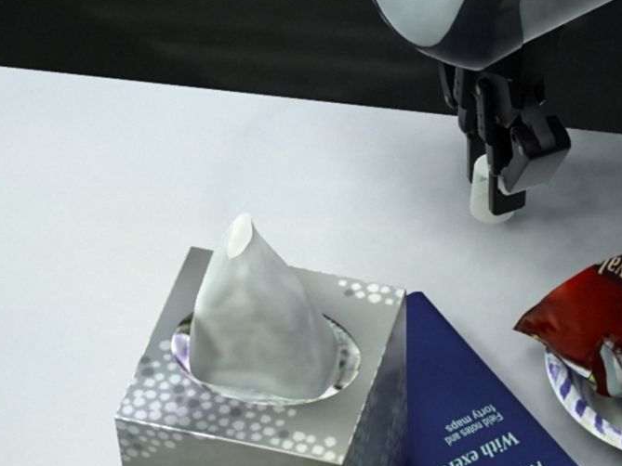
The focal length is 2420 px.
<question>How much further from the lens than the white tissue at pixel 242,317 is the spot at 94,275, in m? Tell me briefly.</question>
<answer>Roughly 0.34 meters.</answer>
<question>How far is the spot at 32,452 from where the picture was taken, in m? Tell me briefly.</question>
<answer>About 1.33 meters.</answer>
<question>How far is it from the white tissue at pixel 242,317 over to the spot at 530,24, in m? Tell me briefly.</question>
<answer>My estimate is 0.20 meters.</answer>
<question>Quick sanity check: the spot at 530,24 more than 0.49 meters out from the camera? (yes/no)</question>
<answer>Yes</answer>
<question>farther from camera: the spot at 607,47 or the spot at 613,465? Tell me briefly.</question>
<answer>The spot at 607,47 is farther.</answer>
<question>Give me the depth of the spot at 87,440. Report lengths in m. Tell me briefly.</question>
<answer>About 1.34 meters.</answer>
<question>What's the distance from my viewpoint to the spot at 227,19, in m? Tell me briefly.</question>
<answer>2.75 meters, roughly.</answer>
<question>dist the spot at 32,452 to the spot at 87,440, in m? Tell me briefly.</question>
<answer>Roughly 0.03 meters.</answer>
